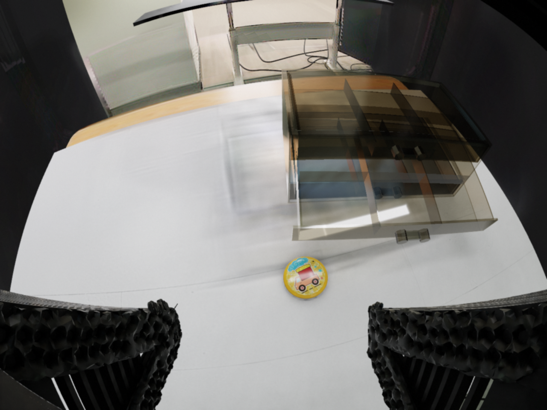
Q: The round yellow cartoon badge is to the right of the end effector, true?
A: Yes
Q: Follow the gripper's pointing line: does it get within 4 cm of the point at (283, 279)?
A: Yes
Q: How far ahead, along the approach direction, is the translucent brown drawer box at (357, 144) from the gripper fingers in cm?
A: 12.9 cm
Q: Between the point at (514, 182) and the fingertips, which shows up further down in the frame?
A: The fingertips
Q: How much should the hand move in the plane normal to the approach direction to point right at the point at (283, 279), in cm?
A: Right by 1.0 cm, then down by 2.7 cm
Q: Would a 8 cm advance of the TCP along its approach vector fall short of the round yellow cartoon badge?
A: Yes
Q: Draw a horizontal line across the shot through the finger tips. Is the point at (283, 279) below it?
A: No
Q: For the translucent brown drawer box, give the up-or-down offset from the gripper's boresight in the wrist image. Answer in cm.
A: Up by 9.8 cm
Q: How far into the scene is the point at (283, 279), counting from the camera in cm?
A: 23.0 cm
